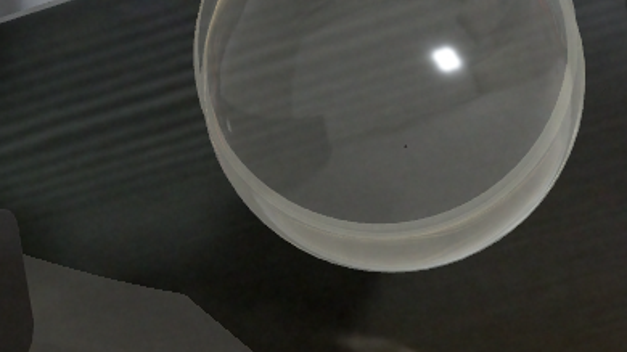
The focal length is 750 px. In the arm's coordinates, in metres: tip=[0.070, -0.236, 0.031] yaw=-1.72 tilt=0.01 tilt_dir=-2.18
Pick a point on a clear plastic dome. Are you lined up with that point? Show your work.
Clear plastic dome: at (307, 119)
Going straight down, the gripper lands at: (383, 173)
Gap right in the image ≈ -0.010 m
Gap up in the image ≈ 0.007 m
Image right, in the arm's axes = (cos(yaw), sin(yaw)) = (cos(-1.72), sin(-1.72)) = (-0.149, -0.989)
Image up, in the arm's axes = (-sin(yaw), cos(yaw)) = (0.989, -0.149)
Move = gap right × image right + gap up × image up = -0.010 × (-0.149, -0.989) + 0.007 × (0.989, -0.149) = (0.008, 0.009) m
Goal = tip + move = (0.070, -0.236) + (0.008, 0.009) = (0.078, -0.227) m
Length of the move = √(0.008² + 0.009²) = 0.012 m
Lined up (within 0.02 m)? 0.012 < 0.02, so yes
